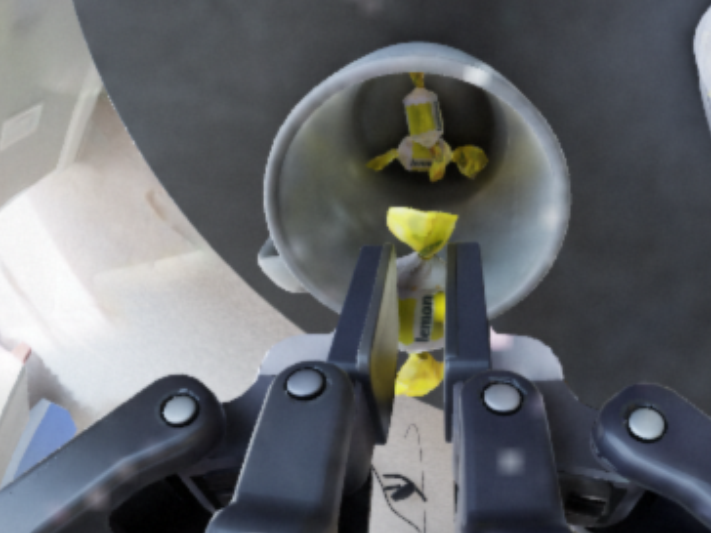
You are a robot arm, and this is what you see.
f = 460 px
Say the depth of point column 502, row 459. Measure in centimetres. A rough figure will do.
approx. 5 cm
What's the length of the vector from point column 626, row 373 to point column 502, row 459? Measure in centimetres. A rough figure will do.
approx. 32 cm
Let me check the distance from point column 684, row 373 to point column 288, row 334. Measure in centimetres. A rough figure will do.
approx. 119 cm
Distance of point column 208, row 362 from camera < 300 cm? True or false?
true
